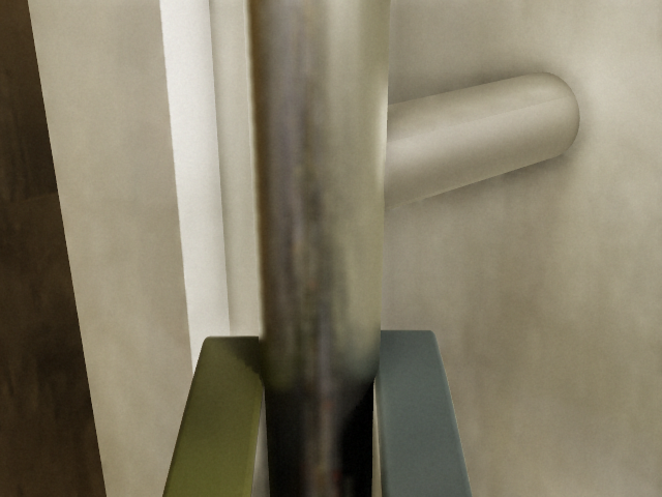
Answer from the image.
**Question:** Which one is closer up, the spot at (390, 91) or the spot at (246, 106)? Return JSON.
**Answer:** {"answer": "spot at (390, 91)"}

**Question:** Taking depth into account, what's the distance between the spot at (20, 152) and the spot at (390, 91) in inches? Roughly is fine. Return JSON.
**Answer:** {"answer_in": 22}

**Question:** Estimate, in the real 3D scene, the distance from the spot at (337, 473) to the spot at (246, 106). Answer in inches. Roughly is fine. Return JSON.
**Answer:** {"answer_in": 3}

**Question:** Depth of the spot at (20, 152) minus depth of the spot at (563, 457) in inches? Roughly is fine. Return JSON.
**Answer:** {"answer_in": 20}

